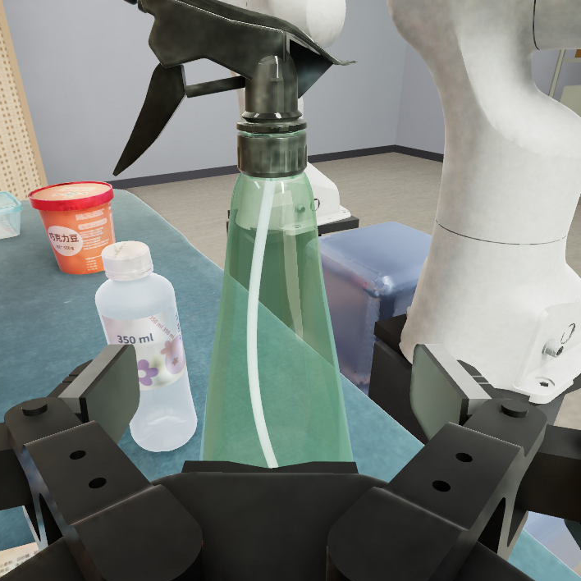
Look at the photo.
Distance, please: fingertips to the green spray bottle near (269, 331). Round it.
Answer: Around 5cm, I'd say.
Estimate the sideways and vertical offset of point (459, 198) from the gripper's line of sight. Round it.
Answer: Approximately 15cm right and 4cm up.
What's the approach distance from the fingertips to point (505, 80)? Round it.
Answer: Roughly 25cm ahead of the tips.
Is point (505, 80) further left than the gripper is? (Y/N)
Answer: N
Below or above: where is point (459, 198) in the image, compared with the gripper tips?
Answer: In the image, point (459, 198) is above the gripper tips.
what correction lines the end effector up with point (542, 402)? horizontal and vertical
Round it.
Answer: 24cm right and 14cm down should do it.
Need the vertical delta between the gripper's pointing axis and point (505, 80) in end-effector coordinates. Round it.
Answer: You need 12cm up.
